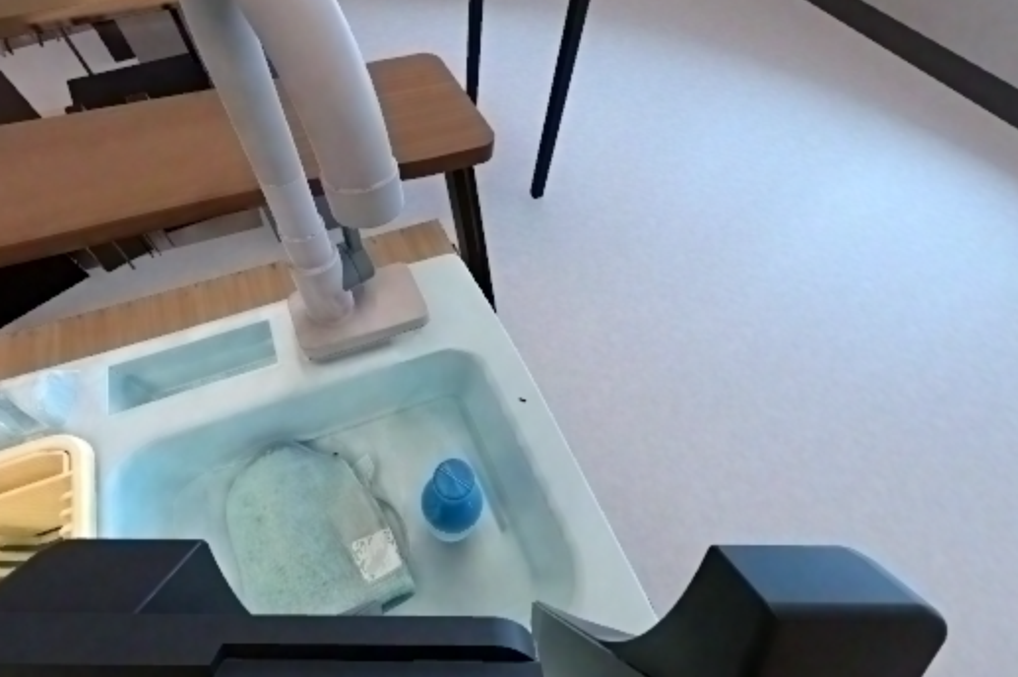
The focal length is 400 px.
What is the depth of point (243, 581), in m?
0.234
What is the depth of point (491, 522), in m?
0.259
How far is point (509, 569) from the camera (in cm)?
24.7
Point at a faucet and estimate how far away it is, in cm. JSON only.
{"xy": [382, 306], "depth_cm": 25.0}
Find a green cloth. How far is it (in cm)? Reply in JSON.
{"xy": [280, 494], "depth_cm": 24.6}
